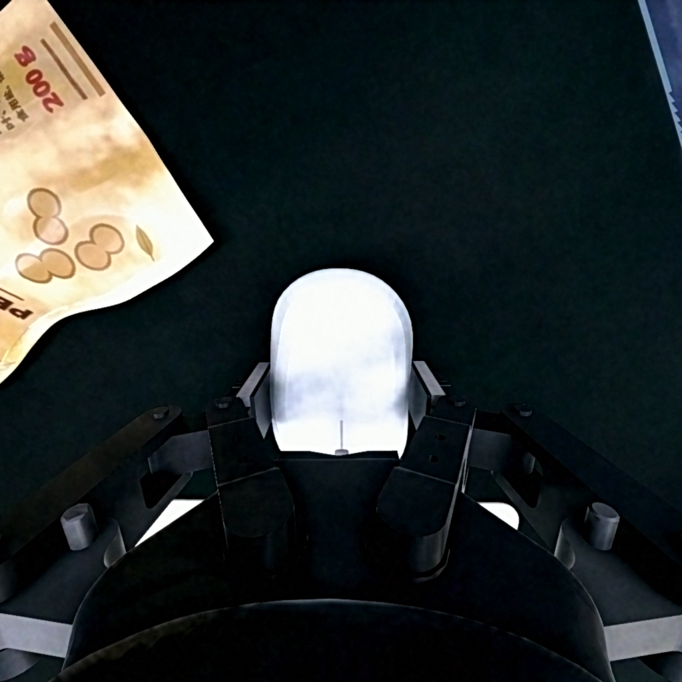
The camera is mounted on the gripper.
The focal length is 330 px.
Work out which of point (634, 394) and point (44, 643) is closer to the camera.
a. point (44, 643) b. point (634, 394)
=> a.
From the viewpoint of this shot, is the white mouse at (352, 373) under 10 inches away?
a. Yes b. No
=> a.
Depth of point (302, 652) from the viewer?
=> 0.9 inches
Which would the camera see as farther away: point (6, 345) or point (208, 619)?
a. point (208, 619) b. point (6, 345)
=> b.
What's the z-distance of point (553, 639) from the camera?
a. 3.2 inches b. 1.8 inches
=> b.
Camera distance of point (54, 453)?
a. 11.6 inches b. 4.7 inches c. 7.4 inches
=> c.
